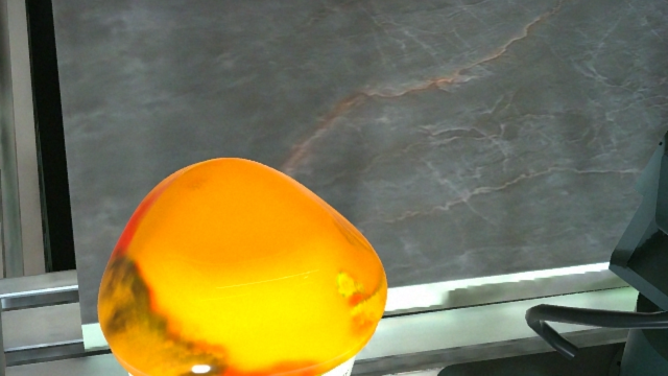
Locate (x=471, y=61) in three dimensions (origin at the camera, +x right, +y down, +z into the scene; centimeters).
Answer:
(6.7, -6.2, 82.4)

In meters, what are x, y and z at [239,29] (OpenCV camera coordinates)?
(-0.047, -0.078, 0.834)

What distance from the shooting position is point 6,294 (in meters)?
0.74

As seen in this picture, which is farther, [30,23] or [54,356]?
[30,23]

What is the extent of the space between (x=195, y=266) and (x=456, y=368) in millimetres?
155

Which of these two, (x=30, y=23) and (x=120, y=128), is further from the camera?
(x=30, y=23)

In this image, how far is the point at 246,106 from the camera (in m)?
0.80

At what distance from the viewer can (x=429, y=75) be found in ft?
2.68

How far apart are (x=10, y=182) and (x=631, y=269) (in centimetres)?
34.5

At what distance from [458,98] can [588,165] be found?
72 mm

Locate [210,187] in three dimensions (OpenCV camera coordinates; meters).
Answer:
(-0.044, 0.000, 0.602)

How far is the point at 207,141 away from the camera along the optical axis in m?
0.78

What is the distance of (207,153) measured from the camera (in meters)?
0.78

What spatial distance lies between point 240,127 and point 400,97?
0.258ft

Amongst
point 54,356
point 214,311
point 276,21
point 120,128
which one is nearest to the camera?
point 214,311

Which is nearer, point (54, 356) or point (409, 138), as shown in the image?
point (54, 356)

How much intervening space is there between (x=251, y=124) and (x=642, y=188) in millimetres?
226

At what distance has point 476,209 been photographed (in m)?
0.76

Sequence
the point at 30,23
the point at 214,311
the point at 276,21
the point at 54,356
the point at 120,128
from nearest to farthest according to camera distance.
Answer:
the point at 214,311
the point at 54,356
the point at 120,128
the point at 276,21
the point at 30,23

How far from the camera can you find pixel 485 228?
751 mm

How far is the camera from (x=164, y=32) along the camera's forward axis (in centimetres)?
83.1

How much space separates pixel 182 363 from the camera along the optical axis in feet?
1.89

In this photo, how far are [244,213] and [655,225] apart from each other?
0.513ft
